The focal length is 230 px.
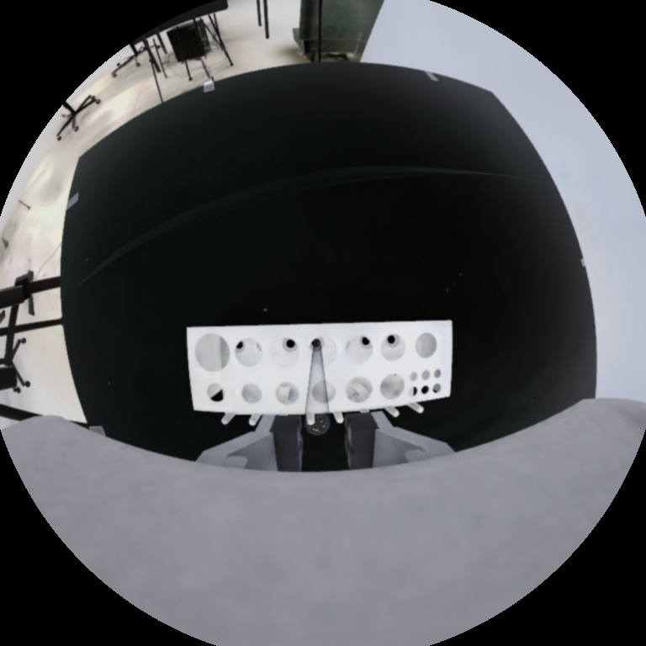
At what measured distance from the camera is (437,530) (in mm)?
20

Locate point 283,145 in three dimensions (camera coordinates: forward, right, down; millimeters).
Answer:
(263, -57, -253)

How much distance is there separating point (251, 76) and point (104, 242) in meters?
0.411

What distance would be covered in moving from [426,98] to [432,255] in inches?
14.81

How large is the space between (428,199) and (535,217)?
0.291 m

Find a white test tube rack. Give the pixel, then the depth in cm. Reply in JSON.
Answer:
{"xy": [211, 365], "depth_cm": 21.6}

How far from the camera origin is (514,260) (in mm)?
295

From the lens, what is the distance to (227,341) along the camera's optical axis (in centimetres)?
17.1

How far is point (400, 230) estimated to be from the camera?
27.5 centimetres

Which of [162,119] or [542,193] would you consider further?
[542,193]

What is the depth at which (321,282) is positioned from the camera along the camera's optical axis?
26.5 centimetres

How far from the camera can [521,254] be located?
11.69 inches

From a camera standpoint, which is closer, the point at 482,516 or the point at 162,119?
the point at 482,516

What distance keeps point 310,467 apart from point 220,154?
44.9cm

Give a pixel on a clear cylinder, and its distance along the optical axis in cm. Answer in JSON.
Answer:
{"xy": [317, 414], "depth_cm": 6.2}

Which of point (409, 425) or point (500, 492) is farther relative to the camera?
point (409, 425)

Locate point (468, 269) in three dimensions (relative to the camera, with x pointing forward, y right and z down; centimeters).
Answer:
(28.4, 20.8, -7.6)

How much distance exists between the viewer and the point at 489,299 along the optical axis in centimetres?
28.7

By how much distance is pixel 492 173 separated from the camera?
0.296m
